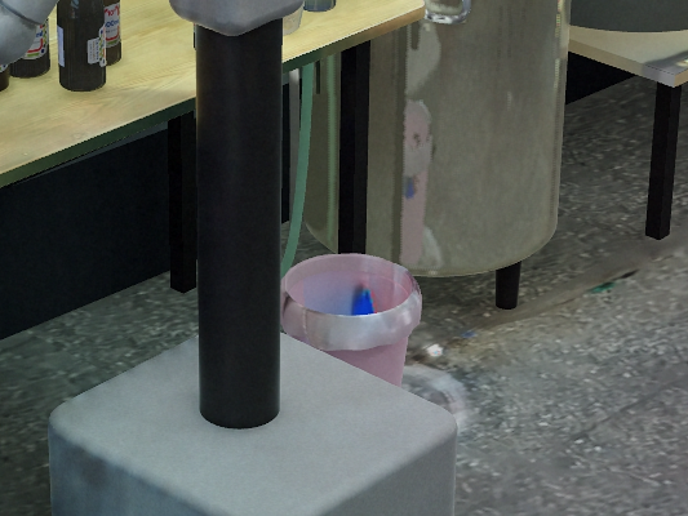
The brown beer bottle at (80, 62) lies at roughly 4.0 meters from the camera.
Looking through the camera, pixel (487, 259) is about 4.8 meters away.
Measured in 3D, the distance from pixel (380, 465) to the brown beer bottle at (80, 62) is 0.8 meters.
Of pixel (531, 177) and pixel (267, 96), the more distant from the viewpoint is pixel (531, 177).
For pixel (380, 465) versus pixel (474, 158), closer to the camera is pixel (380, 465).
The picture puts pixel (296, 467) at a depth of 4.0 meters.
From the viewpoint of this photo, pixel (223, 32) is 3.7 meters away.
